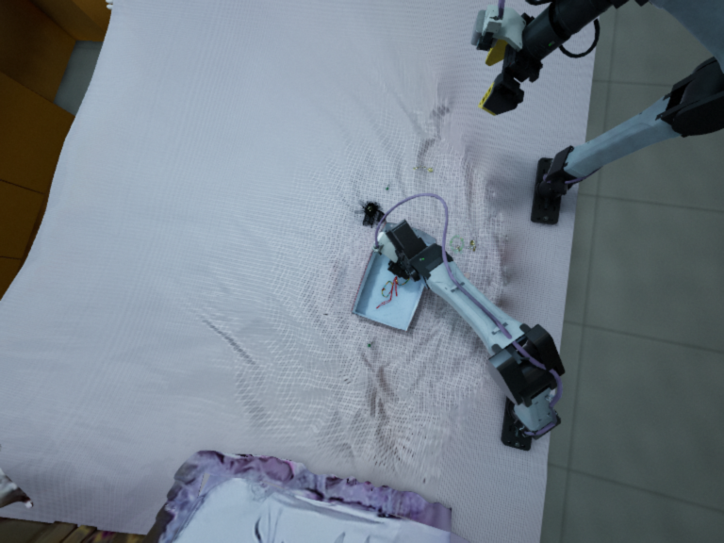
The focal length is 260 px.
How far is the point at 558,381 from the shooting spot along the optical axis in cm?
40.5

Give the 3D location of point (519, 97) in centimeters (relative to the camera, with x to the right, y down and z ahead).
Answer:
(27.8, -30.6, 45.8)

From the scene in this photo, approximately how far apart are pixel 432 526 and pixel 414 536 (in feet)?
0.177

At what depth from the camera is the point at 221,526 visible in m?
0.626

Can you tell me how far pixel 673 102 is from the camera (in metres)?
0.435

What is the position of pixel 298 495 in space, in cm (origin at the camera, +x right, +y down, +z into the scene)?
(-16.3, 57.5, 66.7)

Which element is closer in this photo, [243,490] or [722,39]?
[722,39]

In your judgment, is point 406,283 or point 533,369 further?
point 406,283

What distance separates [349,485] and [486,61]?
1.037 m

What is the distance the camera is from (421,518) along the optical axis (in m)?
0.659

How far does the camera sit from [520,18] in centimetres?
41.9

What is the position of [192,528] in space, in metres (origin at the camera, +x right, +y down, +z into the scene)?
(-0.412, 0.626, 0.633)

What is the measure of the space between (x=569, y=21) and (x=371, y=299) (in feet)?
2.189

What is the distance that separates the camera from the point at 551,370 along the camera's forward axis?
39.8 centimetres

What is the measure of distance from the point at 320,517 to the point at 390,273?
0.648 meters

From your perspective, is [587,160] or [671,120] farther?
[587,160]

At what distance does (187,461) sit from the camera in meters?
0.680

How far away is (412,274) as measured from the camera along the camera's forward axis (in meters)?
0.527

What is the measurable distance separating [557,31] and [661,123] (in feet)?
0.800

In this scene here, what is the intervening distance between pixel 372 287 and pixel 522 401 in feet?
1.556

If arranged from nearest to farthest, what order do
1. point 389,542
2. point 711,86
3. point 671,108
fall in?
point 711,86 < point 671,108 < point 389,542

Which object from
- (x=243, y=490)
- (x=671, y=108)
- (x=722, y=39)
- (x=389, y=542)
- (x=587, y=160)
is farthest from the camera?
(x=243, y=490)

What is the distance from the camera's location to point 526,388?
40.3 centimetres
